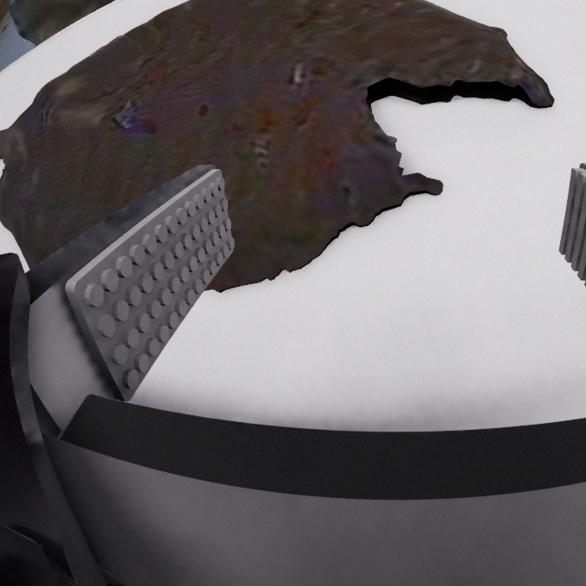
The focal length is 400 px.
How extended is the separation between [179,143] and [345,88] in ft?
0.36

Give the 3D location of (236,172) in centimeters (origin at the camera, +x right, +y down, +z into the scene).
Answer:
(-3.4, -6.7, 21.9)

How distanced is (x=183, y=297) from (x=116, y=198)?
0.21 meters

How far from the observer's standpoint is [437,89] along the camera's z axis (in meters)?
0.21

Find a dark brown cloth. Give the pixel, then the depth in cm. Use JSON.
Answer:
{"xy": [285, 78], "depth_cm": 21.7}

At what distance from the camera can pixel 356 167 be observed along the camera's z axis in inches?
7.71

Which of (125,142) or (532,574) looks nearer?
(532,574)

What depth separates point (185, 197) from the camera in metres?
0.08

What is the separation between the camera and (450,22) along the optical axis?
0.19m

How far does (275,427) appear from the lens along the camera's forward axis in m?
0.03

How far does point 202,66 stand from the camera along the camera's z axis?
24.8 cm

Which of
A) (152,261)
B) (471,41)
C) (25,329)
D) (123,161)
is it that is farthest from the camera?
(123,161)

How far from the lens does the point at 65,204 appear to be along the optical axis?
26.4cm

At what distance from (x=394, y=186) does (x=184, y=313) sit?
154 mm

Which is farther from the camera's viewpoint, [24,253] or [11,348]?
[24,253]

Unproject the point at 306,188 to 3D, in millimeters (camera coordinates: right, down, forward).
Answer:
(7, -55, 208)

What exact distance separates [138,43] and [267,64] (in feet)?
0.47

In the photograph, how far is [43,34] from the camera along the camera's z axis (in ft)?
3.55
